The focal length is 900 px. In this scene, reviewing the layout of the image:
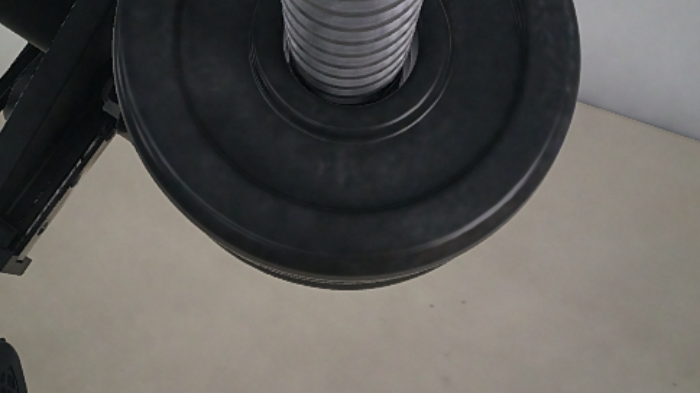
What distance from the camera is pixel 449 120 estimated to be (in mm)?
175

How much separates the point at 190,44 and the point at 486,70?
0.058 metres

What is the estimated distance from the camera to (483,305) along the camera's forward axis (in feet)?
1.644

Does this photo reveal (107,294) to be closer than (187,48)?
No

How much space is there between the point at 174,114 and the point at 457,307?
35.5 centimetres

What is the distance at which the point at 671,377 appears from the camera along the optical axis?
0.440 meters

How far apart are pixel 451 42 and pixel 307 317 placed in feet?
1.147

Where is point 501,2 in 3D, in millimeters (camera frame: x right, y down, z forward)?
(30, -39, 180)

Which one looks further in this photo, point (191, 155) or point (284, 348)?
point (284, 348)

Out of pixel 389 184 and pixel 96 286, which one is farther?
pixel 96 286

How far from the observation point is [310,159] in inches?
6.77

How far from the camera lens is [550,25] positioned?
6.97 inches

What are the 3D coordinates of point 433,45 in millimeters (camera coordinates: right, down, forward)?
(16, -30, 175)

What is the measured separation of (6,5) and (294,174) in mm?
107

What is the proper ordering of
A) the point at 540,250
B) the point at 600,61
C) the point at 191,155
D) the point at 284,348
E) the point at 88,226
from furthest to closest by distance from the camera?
the point at 600,61
the point at 88,226
the point at 540,250
the point at 284,348
the point at 191,155

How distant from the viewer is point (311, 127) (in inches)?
6.76

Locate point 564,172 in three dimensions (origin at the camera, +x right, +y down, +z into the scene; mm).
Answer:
(146, -16, 609)

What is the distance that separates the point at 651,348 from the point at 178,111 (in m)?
0.357

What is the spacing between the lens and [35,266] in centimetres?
58.2

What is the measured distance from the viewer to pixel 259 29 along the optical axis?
17.3 cm

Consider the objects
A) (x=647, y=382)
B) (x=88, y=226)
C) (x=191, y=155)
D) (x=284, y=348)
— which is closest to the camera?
(x=191, y=155)

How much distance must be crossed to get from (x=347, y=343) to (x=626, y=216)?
20.0 cm

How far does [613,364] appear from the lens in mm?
452
